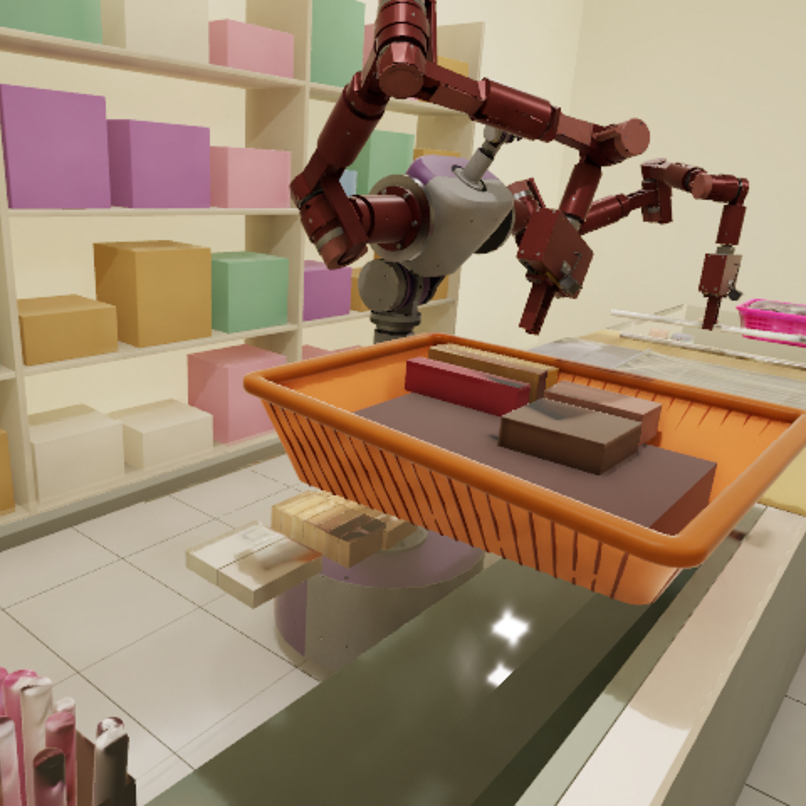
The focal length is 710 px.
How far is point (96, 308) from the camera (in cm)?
237.7
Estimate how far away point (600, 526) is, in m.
0.529
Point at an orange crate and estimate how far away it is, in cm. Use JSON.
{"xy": [331, 387], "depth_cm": 94.8}
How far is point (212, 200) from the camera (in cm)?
272.5
